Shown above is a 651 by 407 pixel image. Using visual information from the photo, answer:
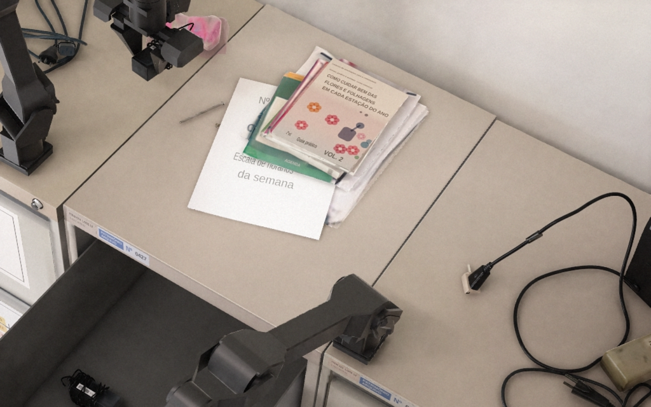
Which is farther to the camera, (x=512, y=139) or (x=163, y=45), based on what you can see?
(x=512, y=139)

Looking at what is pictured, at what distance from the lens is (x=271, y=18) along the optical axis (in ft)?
7.183

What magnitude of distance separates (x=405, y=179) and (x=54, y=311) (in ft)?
2.000

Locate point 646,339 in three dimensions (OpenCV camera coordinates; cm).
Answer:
(47.3, 20.1, 177.1)

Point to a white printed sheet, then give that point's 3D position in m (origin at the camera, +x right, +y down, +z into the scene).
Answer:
[294,199], at (-0.049, -0.007, 1.917)

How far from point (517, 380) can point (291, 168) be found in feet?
1.641

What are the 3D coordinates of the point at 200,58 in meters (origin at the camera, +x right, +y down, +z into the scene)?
(-0.219, -0.255, 2.108)

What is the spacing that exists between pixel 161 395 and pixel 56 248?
0.310 meters

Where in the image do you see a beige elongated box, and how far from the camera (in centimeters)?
(634,365), 174.2 centimeters

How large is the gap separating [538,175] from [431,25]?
311 mm

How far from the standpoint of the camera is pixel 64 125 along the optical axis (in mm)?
1980

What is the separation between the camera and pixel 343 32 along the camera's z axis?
85.15 inches

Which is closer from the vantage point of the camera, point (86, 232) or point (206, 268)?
point (206, 268)

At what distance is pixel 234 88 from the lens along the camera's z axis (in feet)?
6.787

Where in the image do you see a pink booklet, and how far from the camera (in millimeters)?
(332, 120), 1990 millimeters

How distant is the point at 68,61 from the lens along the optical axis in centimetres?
206.8

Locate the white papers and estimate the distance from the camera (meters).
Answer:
(337, 203), 1.927 meters

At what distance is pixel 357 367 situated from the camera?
173.9cm

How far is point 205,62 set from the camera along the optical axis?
6.900 feet

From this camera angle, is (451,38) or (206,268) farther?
(451,38)

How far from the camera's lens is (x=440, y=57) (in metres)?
2.078
